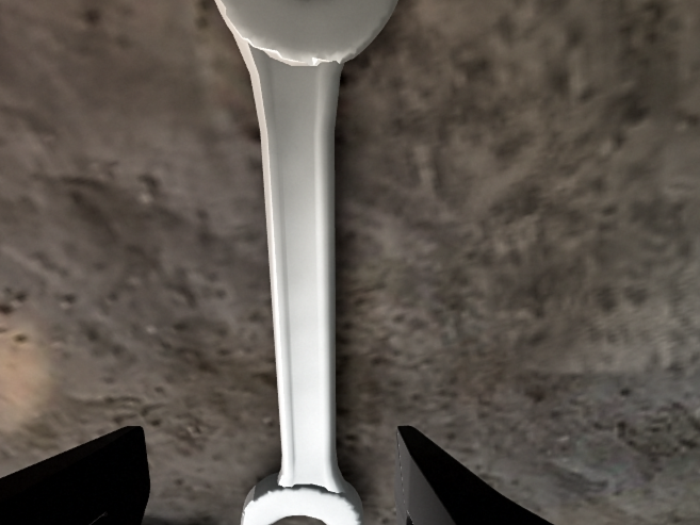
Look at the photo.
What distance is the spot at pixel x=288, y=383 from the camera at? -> Around 14.2 cm
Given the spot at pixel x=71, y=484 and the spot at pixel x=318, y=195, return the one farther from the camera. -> The spot at pixel x=318, y=195
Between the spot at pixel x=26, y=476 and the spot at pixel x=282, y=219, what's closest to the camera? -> The spot at pixel x=26, y=476
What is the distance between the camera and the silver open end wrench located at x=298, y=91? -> Around 10.3 cm
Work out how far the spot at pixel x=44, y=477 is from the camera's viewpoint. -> Around 6.0 cm
